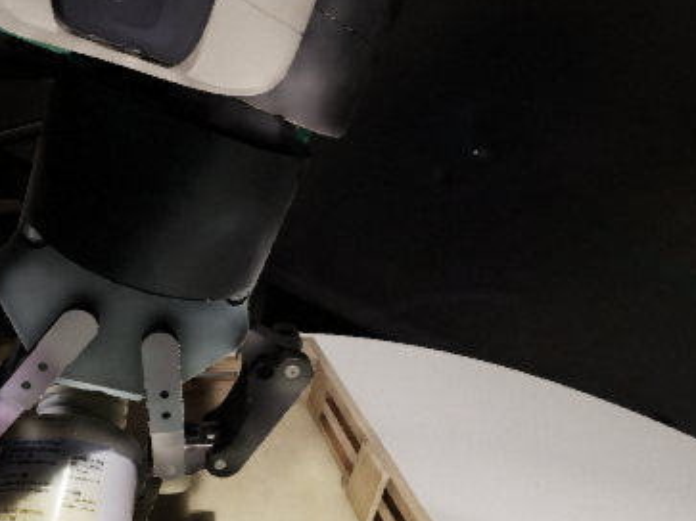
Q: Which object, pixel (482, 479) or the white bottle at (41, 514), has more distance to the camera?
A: pixel (482, 479)
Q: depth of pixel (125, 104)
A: 122 mm
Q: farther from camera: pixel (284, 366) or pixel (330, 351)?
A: pixel (330, 351)
